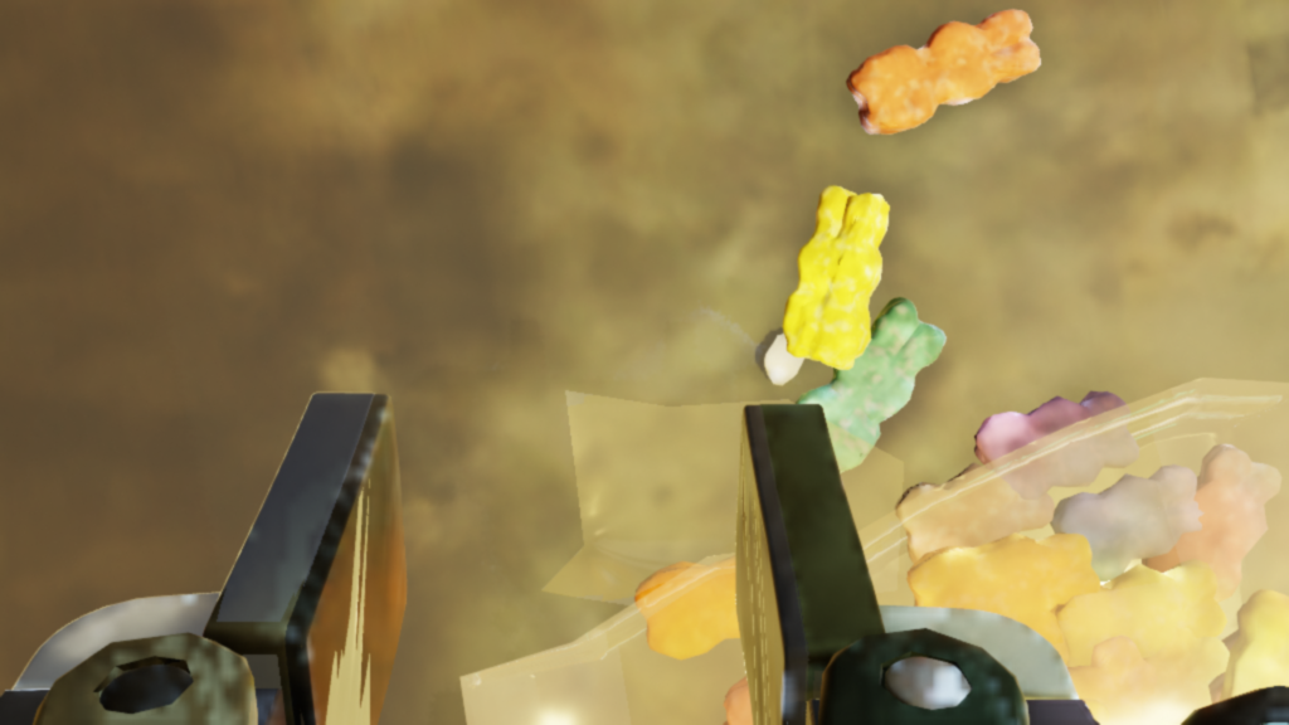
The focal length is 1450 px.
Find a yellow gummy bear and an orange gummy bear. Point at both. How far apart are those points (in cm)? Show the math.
Yellow gummy bear: at (833, 264), depth ≈ 22.3 cm
Orange gummy bear: at (952, 72), depth ≈ 22.3 cm
Difference in the image plane ≈ 3.5 cm
Depth difference = 22.3 − 22.3 = 0.0 cm
Distance = √(difference in the image plane² + depth difference²) = √(3.5² + 0.0²) = 3.5 cm
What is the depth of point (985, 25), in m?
0.223
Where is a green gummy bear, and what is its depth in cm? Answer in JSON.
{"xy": [893, 363], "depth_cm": 22.5}
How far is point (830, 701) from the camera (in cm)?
8.1
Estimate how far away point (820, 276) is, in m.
0.224
